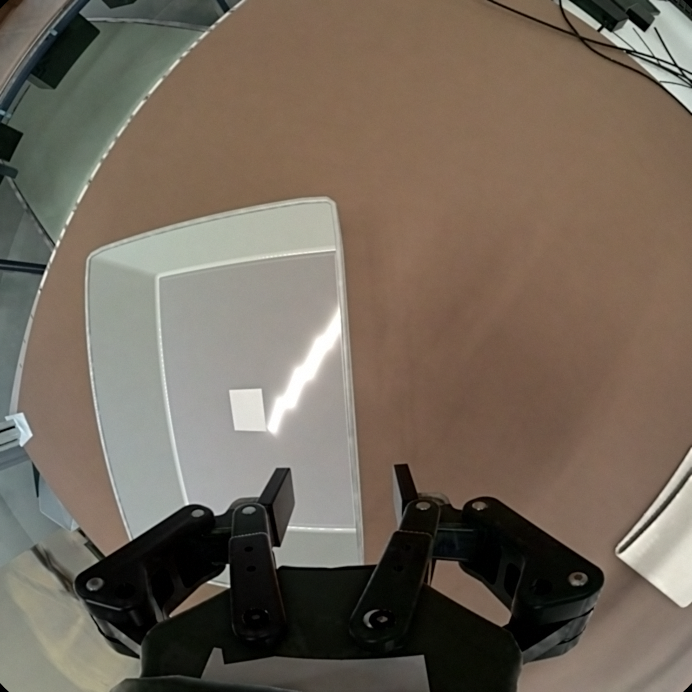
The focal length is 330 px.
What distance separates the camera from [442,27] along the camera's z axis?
10.74 inches

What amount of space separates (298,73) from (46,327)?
52.4 centimetres

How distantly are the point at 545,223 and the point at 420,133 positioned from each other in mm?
157

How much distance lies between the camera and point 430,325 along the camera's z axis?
1.000ft

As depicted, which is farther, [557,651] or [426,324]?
[426,324]

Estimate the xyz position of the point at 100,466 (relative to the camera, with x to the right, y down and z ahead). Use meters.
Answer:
(-0.368, 0.180, 0.381)

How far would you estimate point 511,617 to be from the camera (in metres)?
0.062

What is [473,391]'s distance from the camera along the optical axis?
0.303 meters

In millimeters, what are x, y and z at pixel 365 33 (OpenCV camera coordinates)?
(24, -392, 288)

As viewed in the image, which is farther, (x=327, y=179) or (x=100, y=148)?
(x=100, y=148)

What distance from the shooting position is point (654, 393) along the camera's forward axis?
270mm

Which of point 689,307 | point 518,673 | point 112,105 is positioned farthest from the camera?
point 112,105

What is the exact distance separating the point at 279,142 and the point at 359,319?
0.215 metres

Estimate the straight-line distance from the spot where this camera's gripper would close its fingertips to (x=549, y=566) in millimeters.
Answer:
108

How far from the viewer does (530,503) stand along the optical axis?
0.985 feet

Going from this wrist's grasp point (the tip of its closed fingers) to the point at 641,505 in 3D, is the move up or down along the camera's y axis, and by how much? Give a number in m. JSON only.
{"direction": "down", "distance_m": 0.143}

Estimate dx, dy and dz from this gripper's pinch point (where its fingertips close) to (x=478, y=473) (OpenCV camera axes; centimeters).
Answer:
(13.7, 6.4, 15.4)

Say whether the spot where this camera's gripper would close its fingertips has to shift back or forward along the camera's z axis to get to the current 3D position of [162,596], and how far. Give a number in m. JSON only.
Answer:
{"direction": "back", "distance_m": 0.078}

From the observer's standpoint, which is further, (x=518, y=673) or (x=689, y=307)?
(x=689, y=307)

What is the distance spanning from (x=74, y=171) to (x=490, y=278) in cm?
165.9

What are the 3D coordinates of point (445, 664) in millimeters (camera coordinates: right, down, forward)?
(19, 61, 41)

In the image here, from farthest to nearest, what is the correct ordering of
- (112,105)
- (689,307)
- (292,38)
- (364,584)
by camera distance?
(112,105) → (292,38) → (689,307) → (364,584)

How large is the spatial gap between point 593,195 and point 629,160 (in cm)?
9.4

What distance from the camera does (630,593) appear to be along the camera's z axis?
0.918ft

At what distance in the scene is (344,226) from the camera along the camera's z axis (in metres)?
0.310

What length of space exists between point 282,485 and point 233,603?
0.249ft

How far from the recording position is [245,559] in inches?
2.88
